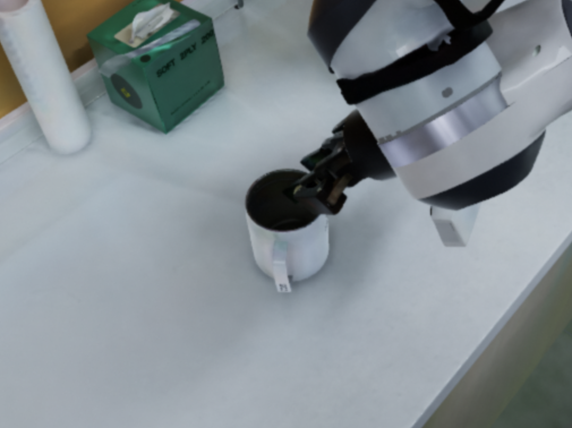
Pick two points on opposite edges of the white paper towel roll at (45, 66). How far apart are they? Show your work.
Real span ≈ 5.7 cm
Opposite edges: (18, 79), (64, 58)
Apparent span = sqrt((64 - 18)^2 + (79 - 58)^2) = 51 px
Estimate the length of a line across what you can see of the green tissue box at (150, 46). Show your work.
Real span ≈ 15.8 cm
Opposite edges: (123, 8), (196, 109)
Apparent span = sqrt((196 - 123)^2 + (109 - 8)^2) = 125 px
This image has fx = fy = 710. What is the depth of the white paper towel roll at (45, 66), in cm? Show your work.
Distance = focal length * real span / apparent span = 710 * 5.7 / 51 = 79.4 cm
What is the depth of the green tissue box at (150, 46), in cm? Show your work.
Distance = focal length * real span / apparent span = 710 * 15.8 / 125 = 89.7 cm
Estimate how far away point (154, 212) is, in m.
0.847
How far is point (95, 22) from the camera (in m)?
0.947
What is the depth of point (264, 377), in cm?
70.4
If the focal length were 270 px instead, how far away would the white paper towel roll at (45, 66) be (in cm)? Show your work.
Distance = focal length * real span / apparent span = 270 * 5.7 / 51 = 30.2 cm
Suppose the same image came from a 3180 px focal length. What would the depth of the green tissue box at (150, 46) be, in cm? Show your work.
Distance = focal length * real span / apparent span = 3180 * 15.8 / 125 = 402.0 cm
